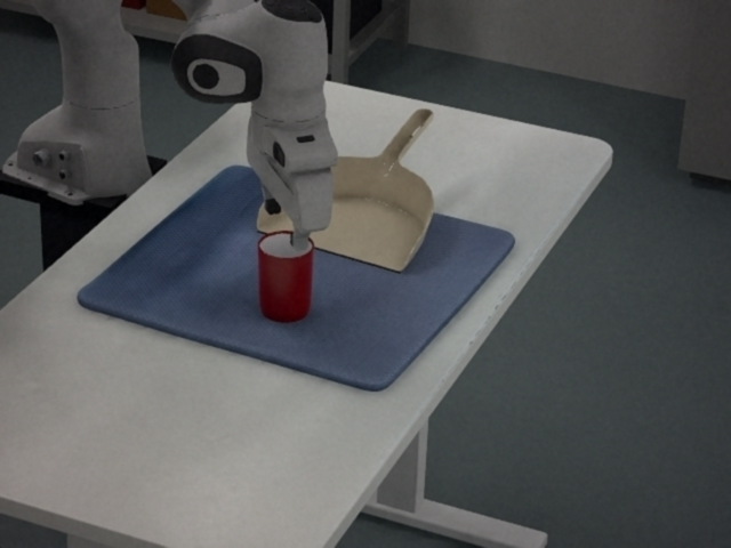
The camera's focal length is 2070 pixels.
Q: By what amount is the surface at (479, 502) deeper than the blue placemat at (176, 285)?
A: 1.55 m B: 0.86 m
A: B: 0.86 m
Q: what depth is the beige dustpan at (391, 219) at
A: 4.85 m B: 8.44 m C: 2.79 m D: 14.68 m
A: C: 2.79 m
Q: Work out how far the red cup at (289, 291) is from the blue placemat at (176, 285).
A: 0.06 m B: 0.17 m C: 0.10 m D: 0.03 m
A: B: 0.17 m
Q: What's the distance to the red cup at (289, 291) from the camera position?
A: 7.65 m B: 2.53 m C: 4.40 m
A: B: 2.53 m
